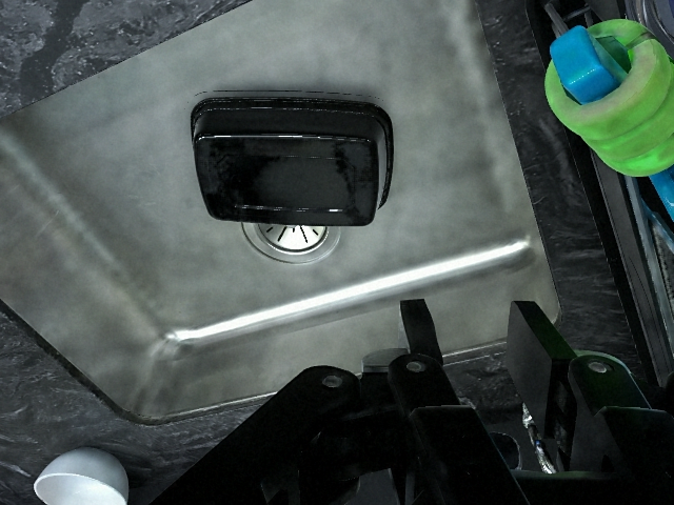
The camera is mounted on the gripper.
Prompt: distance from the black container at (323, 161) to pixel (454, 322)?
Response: 233 millimetres

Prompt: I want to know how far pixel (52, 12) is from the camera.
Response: 386 millimetres

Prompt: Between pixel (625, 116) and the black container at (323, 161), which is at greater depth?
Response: The black container at (323, 161)

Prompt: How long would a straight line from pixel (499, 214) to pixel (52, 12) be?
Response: 468 millimetres

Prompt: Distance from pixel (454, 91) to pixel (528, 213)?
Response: 164 millimetres

